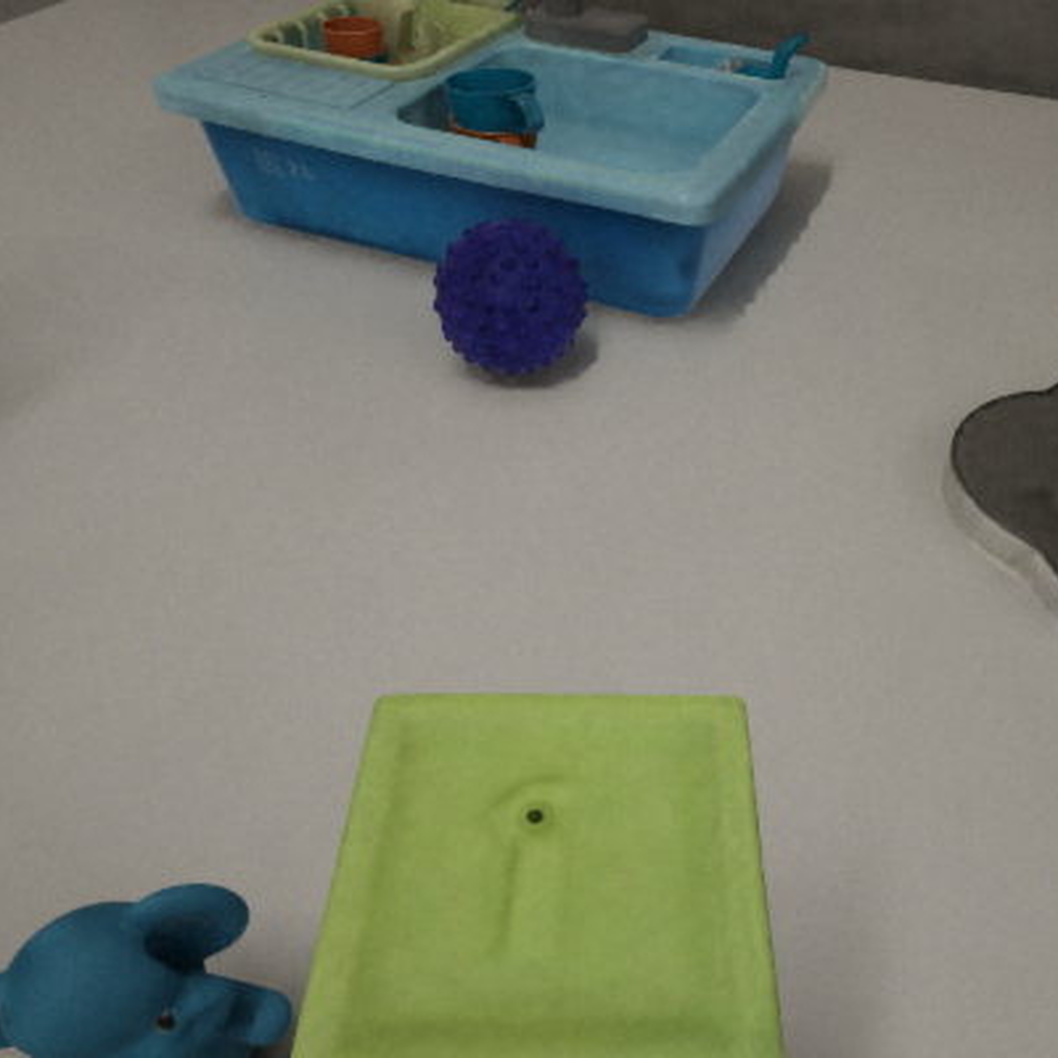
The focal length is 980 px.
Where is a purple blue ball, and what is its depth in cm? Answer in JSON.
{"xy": [517, 302], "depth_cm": 51.7}
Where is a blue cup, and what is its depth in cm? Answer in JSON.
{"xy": [506, 101], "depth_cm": 60.5}
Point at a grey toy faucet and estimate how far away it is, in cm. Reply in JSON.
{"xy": [596, 30], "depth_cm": 69.2}
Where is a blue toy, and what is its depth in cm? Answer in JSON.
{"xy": [136, 972], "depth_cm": 23.9}
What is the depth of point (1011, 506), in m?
0.47
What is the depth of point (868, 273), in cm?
67.8
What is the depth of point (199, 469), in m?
0.50
